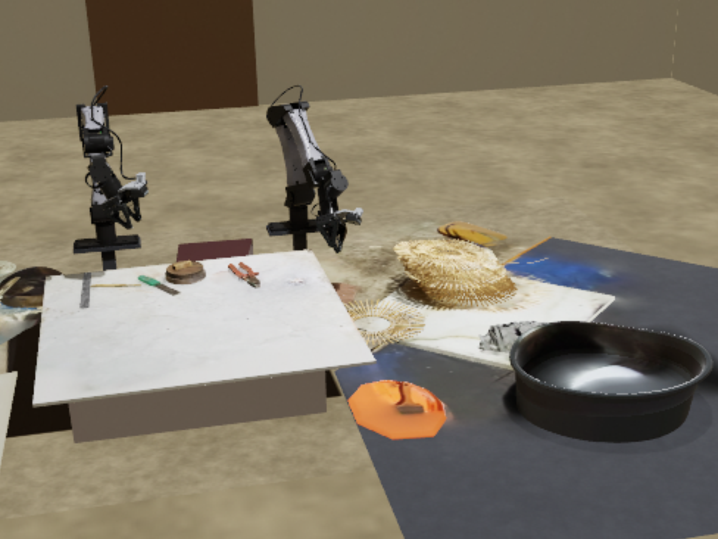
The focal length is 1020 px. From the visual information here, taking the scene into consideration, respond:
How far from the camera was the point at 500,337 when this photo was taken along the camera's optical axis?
9.240ft

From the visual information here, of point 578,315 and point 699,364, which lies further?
point 578,315

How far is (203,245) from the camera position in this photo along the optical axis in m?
3.531

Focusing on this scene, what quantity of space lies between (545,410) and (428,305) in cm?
77.4

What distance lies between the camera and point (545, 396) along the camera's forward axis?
2427mm

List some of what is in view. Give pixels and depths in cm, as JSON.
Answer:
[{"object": "black round container", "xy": [559, 383], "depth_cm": 262.1}, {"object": "brown round disc", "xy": [199, 274], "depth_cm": 294.8}]

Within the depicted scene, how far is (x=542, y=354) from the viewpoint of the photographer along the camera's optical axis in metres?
2.714

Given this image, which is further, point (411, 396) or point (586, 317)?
point (586, 317)

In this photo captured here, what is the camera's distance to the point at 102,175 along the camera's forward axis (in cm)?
277.4

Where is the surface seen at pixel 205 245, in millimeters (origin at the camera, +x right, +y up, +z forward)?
(-533, 84, 3531)

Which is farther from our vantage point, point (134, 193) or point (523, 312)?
point (523, 312)

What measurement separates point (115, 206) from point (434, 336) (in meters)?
0.975

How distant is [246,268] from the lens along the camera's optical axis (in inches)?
118.18

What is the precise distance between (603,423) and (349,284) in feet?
3.829

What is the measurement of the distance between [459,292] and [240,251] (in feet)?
2.624

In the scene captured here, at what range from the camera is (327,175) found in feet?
10.211

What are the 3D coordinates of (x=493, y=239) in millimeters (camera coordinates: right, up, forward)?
(485, 109, 3674)

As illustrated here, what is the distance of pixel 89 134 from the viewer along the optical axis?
282.9cm
